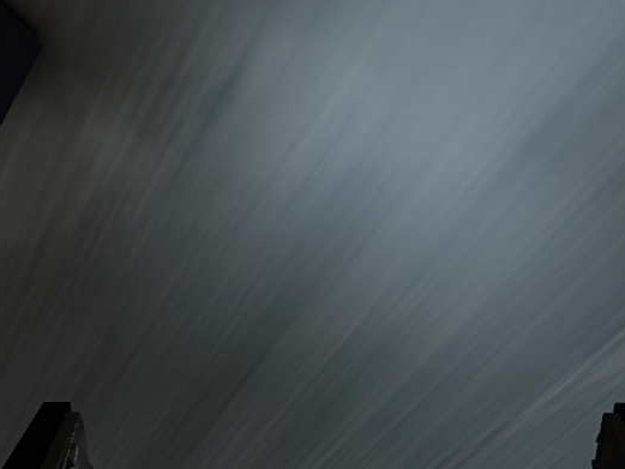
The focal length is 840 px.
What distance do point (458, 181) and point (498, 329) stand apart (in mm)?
101

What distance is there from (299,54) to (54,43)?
0.270 ft

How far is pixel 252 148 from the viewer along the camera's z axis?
0.319 meters

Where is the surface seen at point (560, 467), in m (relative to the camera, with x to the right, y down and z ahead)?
(0.150, 0.141, 0.506)

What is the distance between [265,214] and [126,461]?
7.43 inches

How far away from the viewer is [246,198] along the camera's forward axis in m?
0.336

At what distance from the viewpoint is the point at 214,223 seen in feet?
1.125

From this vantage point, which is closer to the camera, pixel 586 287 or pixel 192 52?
pixel 192 52

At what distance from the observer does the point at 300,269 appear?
0.366 metres

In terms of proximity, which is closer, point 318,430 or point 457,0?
point 457,0

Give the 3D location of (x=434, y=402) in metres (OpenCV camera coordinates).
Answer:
(0.065, 0.089, 0.446)

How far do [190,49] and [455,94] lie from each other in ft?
0.324

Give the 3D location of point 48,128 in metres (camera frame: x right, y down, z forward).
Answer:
(-0.095, -0.038, 0.304)

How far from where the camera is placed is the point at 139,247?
348mm

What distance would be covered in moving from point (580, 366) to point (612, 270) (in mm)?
72

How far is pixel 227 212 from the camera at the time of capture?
340 millimetres

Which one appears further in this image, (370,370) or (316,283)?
(370,370)

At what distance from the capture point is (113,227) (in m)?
0.339

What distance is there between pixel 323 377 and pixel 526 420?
0.417 feet

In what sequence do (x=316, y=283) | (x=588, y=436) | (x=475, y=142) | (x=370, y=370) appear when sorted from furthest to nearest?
(x=588, y=436) → (x=370, y=370) → (x=316, y=283) → (x=475, y=142)

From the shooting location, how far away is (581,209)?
359mm

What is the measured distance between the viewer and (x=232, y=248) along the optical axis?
354 millimetres

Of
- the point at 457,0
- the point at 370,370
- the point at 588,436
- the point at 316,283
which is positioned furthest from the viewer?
the point at 588,436
